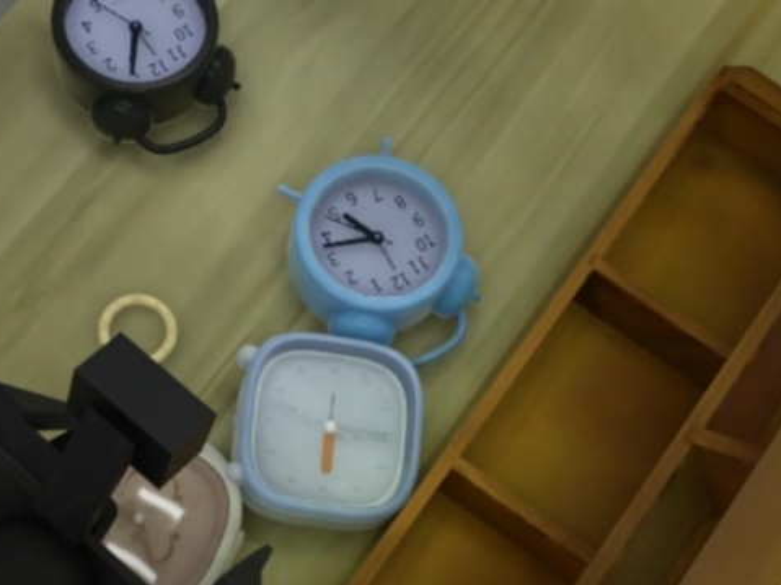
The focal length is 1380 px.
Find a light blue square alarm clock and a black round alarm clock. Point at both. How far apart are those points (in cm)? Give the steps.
Light blue square alarm clock: pixel (348, 440), depth ≈ 66.7 cm
Black round alarm clock: pixel (172, 46), depth ≈ 71.3 cm
Offset in the image plane ≈ 22.3 cm
Depth offset = 71.3 − 66.7 = 4.6 cm
Straight-line distance = √(offset in the image plane² + depth offset²) = √(22.3² + 4.6²) = 22.8 cm
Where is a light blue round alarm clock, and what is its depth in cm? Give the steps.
Pixel: (346, 222)
Opposite edges: (337, 164), (427, 363)
Size in the image = √((427 − 337)² + (363 − 164)²) = 218 px
Physical size ≈ 11.1 cm
Depth = focal length × physical size ÷ size in the image = 1380 × 11.1 ÷ 218 = 70.3 cm
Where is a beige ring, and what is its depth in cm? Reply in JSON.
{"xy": [170, 316], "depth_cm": 70.6}
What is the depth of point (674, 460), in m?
0.490
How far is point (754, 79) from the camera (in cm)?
72.8
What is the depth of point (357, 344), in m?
0.677
